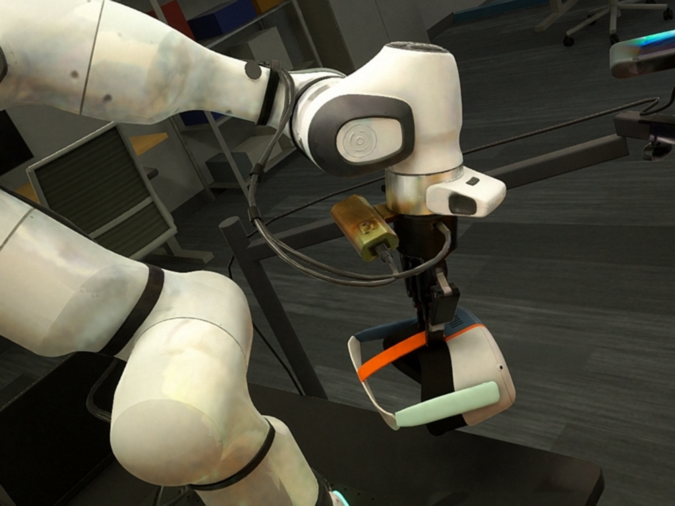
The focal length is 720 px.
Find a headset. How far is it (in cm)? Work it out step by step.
Pixel: (473, 375)
Endpoints: (367, 393), (500, 352)
Apparent size = √((500 − 367)² + (393 − 352)²) = 139 px
Actual size ≈ 17.7 cm
Distance = focal length × actual size / apparent size = 720 × 17.7 / 139 = 91.7 cm
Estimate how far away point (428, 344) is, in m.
0.883
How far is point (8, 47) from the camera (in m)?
0.609
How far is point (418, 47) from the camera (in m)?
0.734
